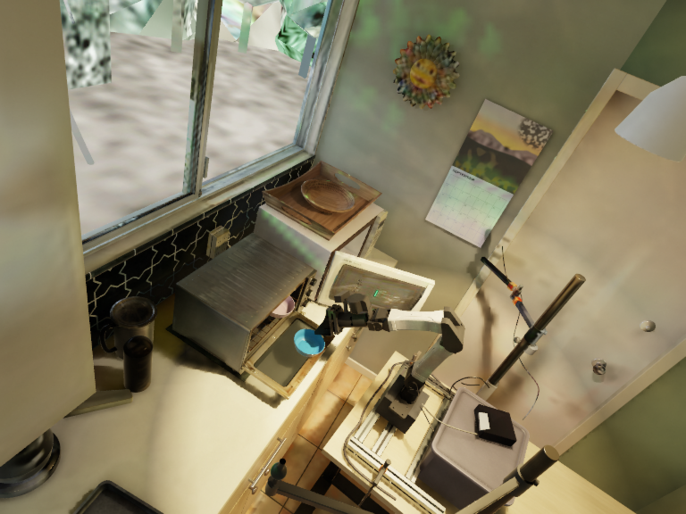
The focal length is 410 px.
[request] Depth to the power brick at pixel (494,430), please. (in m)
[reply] 1.5
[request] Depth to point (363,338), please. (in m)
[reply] 2.7
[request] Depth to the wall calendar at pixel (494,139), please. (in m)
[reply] 1.8
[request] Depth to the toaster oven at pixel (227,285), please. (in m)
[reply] 1.4
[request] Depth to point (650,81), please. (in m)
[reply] 1.5
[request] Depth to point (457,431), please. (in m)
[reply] 1.5
